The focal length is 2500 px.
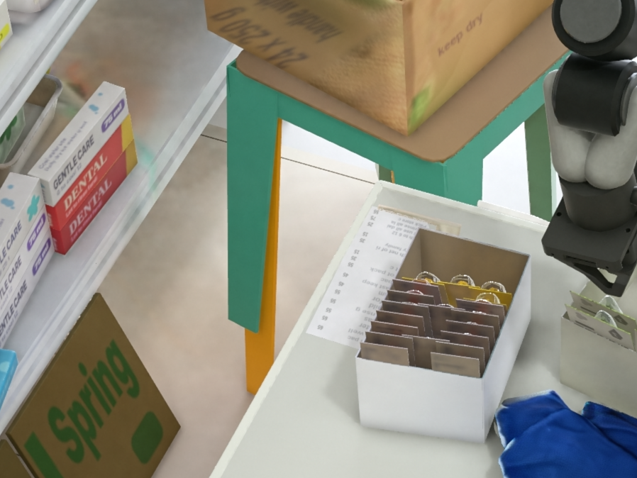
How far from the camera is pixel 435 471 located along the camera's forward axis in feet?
6.740

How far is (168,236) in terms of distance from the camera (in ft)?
11.117

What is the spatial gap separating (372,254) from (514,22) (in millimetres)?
621

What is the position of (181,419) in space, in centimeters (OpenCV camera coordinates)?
(-17.4, 23.0, 317.3)

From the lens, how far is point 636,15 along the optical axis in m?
1.798

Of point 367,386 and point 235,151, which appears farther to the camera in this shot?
point 235,151

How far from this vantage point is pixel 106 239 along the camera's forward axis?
3011 mm

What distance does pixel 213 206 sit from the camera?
342.1 cm

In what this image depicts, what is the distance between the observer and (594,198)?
186.9 cm

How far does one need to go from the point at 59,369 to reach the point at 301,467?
0.939 m

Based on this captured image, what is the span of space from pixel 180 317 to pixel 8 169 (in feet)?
1.229

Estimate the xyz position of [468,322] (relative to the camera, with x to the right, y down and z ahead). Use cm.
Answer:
(12.3, 6.8, 204.0)

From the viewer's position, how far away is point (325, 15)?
264.8 centimetres

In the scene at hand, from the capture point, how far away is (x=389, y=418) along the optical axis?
2074mm

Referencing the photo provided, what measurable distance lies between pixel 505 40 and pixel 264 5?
272mm

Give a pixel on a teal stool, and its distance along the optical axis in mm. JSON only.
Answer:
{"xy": [518, 82], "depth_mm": 2732}

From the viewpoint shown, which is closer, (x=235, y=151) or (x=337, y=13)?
(x=337, y=13)

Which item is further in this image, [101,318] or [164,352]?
[164,352]

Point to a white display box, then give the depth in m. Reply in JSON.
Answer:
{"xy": [447, 401], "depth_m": 2.039}
